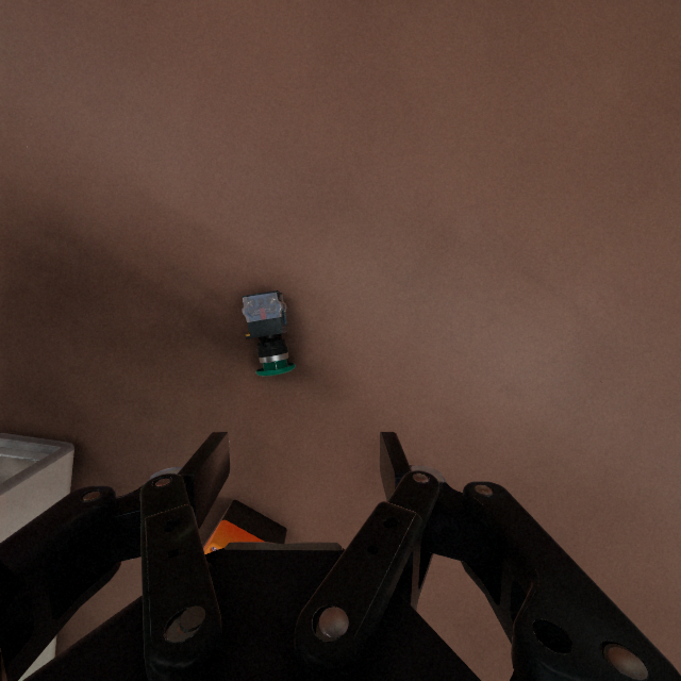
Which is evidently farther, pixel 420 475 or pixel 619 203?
pixel 619 203

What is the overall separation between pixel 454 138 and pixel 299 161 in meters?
0.149

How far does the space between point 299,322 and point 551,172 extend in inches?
11.27

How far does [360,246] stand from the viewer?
0.313 metres

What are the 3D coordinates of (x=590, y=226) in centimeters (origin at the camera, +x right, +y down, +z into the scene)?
(24.7, -11.3, 31.1)

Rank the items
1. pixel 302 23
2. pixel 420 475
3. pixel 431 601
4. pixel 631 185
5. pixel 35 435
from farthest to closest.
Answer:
pixel 431 601 > pixel 35 435 > pixel 631 185 > pixel 302 23 > pixel 420 475

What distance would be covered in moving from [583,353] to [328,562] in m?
0.365

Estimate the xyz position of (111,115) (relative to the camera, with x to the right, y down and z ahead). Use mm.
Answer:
(-214, -210, 294)

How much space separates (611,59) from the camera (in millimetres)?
290

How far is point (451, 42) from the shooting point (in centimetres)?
28.7

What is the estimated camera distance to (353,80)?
11.46 inches

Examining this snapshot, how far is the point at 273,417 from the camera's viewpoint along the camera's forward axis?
0.338 metres

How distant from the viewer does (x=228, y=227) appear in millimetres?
309

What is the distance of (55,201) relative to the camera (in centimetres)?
30.4

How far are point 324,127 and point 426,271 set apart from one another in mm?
168

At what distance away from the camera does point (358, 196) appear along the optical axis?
0.306m

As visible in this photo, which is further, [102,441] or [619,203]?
[102,441]
